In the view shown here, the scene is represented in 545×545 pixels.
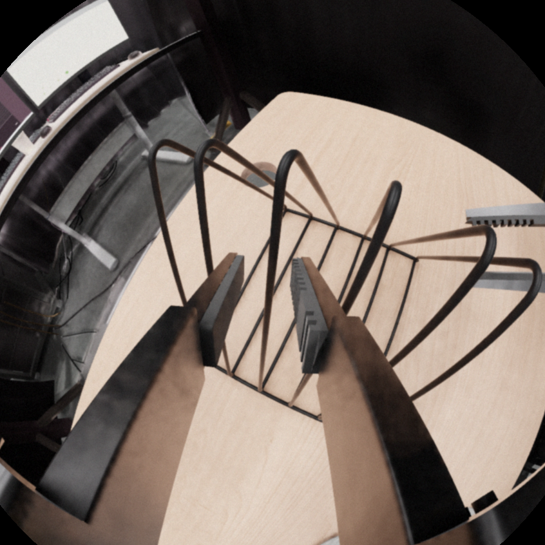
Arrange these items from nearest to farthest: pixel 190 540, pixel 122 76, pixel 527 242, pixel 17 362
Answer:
1. pixel 190 540
2. pixel 527 242
3. pixel 122 76
4. pixel 17 362

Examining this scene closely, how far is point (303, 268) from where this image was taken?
0.08 metres

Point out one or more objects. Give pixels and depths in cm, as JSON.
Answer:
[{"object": "black wire rack", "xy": [286, 162], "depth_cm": 6.2}]

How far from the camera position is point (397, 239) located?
0.782 feet

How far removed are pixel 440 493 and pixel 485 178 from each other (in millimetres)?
449

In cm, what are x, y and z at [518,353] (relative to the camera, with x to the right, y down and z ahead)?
(30.2, 8.9, 16.2)

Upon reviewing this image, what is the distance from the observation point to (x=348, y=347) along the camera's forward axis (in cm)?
3.4

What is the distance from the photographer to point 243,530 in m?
0.14

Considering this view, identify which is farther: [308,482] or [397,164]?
[397,164]

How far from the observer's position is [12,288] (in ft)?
2.39

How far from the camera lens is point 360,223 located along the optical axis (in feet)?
0.82

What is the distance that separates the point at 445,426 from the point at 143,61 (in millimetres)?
1251

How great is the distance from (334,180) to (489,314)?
0.25m

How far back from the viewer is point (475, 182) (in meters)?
0.25

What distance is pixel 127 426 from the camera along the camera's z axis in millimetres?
18

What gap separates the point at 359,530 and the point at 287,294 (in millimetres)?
220

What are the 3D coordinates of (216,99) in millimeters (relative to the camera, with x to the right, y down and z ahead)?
(-399, -1287, 1396)

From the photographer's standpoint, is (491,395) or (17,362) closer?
(491,395)
